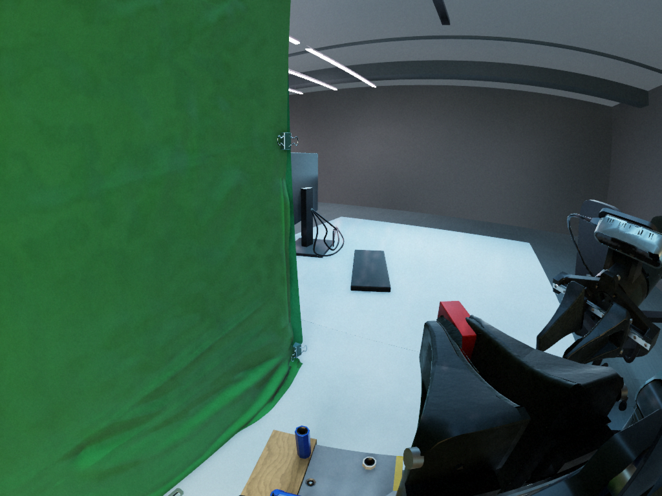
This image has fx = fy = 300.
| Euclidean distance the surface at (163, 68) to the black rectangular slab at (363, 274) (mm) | 960 |
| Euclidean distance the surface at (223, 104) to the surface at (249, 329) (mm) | 375 |
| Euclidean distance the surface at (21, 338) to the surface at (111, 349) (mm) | 117 |
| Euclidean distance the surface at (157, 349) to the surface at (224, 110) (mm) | 343 |
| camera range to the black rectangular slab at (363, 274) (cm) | 112.6 |
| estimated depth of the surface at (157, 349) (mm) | 338 |
